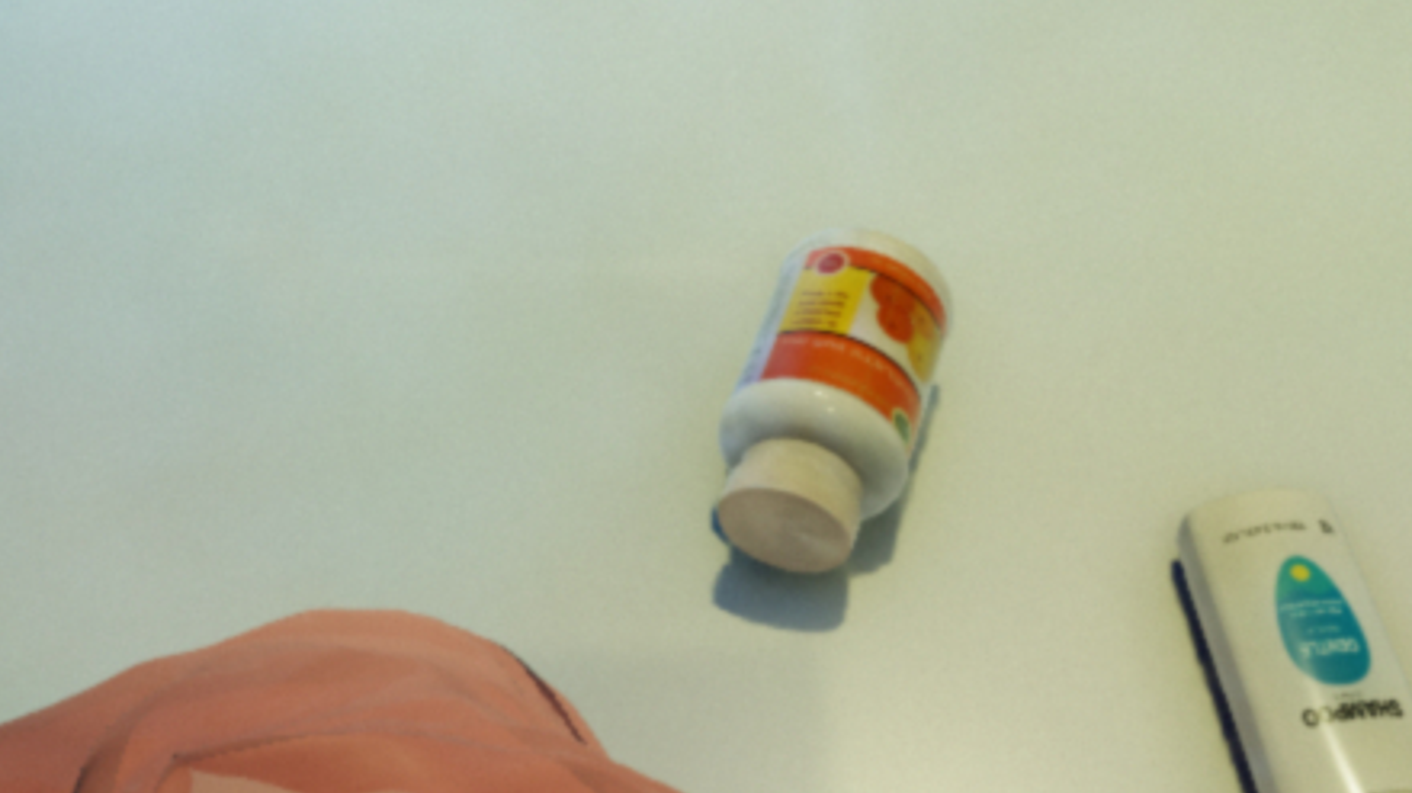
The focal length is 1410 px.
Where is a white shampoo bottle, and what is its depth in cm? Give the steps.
Position in the image: (1355, 695)
Endpoints: (1222, 683), (1385, 627)
Apparent size = √((1385 - 1222)² + (683 - 627)²) = 172 px
True size ≈ 4.6 cm
Depth = focal length × true size / apparent size = 1410 × 4.6 / 172 = 37.7 cm
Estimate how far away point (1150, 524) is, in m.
0.43
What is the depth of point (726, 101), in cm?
53.6
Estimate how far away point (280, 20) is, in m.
0.56
